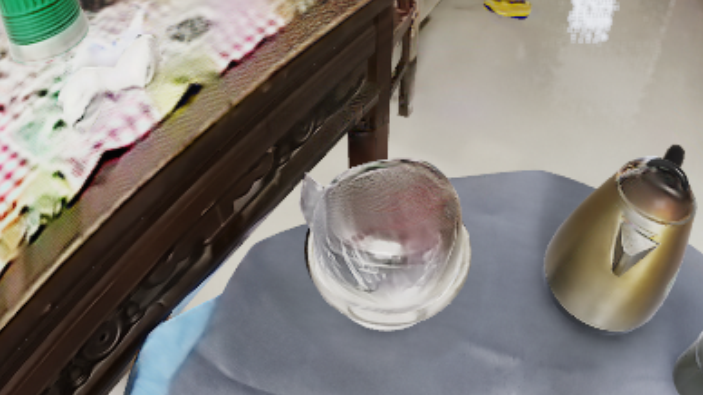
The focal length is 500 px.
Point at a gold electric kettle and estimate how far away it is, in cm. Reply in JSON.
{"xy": [647, 198], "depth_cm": 43.1}
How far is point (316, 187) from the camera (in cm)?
51.8
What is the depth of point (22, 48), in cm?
63.3
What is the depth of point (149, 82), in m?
0.573
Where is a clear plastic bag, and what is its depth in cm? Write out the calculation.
Position in the image: (394, 247)
Edge pixels: (313, 251), (462, 223)
Size in pixels = sqrt((462 - 313)^2 + (251 - 223)^2) = 152 px
Real size ≈ 15.5 cm
Distance from the camera = focal length * real size / size in pixels = 500 * 15.5 / 152 = 51.0 cm
